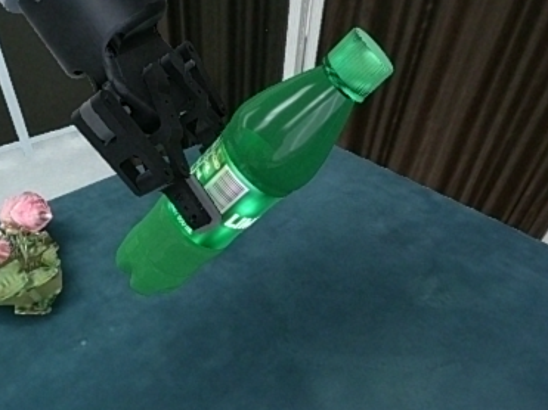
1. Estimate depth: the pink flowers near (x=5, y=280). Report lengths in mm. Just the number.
383
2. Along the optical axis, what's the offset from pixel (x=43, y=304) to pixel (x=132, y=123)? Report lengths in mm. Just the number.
-180
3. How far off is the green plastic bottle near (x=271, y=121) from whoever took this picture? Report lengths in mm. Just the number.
248
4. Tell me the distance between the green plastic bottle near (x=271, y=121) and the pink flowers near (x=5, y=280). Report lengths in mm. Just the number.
323
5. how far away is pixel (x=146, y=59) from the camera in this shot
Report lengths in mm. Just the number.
265
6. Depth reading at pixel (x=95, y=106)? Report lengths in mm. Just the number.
212
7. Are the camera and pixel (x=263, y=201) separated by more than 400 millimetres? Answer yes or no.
No.
